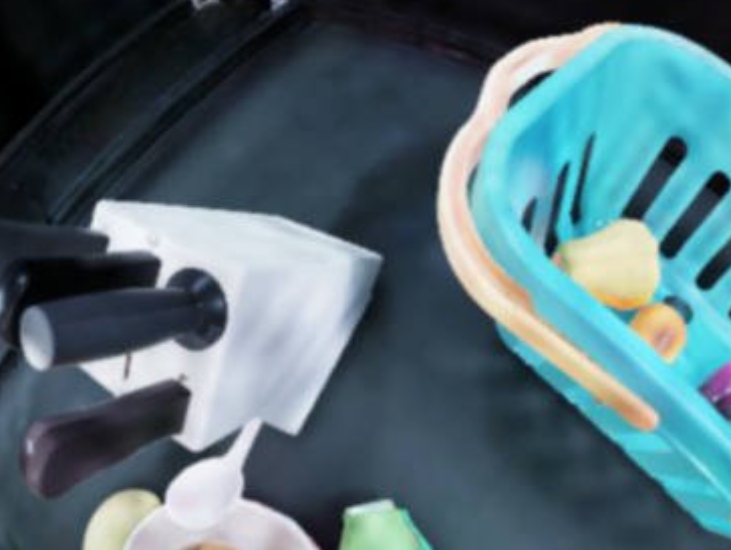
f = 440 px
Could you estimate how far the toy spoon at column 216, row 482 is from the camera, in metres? That's 0.15 m.
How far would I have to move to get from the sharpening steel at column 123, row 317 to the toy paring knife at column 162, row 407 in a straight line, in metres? 0.04 m or so.
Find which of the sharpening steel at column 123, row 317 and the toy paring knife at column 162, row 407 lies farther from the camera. That's the toy paring knife.
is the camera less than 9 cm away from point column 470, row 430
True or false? false
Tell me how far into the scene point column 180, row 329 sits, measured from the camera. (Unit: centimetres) About 10 cm.
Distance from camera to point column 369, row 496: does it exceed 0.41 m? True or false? false
